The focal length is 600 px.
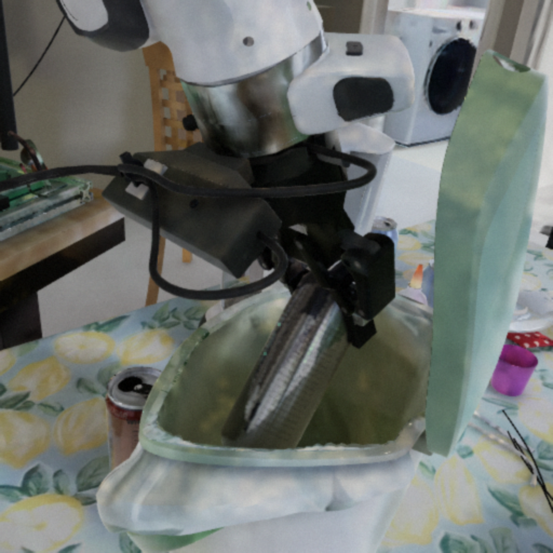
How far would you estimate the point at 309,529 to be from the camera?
389 millimetres

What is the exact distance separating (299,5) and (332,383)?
380 millimetres

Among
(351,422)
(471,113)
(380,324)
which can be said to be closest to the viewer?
(471,113)

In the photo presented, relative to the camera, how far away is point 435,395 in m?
0.289

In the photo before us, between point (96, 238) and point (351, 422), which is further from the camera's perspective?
point (96, 238)

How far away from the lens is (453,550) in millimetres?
576

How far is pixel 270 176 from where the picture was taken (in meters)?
0.352

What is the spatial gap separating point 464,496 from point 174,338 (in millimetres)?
434

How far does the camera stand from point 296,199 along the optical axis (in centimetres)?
36.4

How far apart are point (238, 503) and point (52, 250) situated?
0.726 meters

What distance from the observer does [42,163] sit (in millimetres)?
1096

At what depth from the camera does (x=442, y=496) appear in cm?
63.5

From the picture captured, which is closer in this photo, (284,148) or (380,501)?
(284,148)

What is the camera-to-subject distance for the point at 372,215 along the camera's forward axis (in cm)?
77.6

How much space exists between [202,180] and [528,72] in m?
0.183

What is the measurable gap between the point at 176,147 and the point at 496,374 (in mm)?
1571

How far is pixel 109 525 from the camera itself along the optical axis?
372 millimetres

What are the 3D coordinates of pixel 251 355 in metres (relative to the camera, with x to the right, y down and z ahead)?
(-0.024, 0.075, 0.564)

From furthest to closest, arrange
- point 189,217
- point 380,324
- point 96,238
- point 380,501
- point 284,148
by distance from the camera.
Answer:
point 96,238 → point 380,324 → point 380,501 → point 284,148 → point 189,217

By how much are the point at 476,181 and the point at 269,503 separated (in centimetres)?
21.9

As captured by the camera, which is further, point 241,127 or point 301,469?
point 301,469

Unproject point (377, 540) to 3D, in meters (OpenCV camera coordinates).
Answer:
(0.076, 0.198, 0.450)

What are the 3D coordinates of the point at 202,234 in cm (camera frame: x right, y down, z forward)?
(-3.7, -2.1, 30.0)
